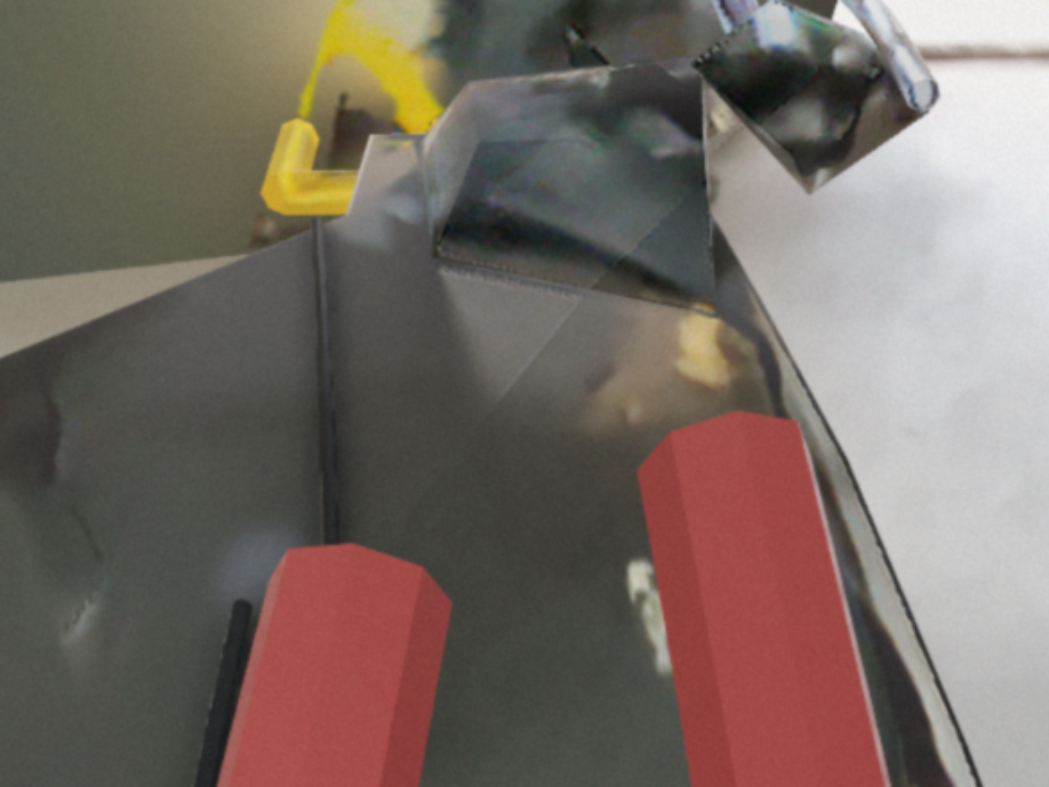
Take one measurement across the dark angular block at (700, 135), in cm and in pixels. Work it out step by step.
Physical size ≈ 15.9 cm
Endpoints: (474, 265), (899, 23)
Apparent size = sqrt((899 - 474)^2 + (265 - 23)^2) = 489 px
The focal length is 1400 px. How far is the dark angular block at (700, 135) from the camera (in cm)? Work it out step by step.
Depth = focal length * physical size / apparent size = 1400 * 15.9 / 489 = 45.5 cm
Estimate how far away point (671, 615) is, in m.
0.104
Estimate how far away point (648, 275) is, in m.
0.455
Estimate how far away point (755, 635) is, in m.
0.097
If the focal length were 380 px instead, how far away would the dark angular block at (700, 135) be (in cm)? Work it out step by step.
Depth = focal length * physical size / apparent size = 380 * 15.9 / 489 = 12.4 cm
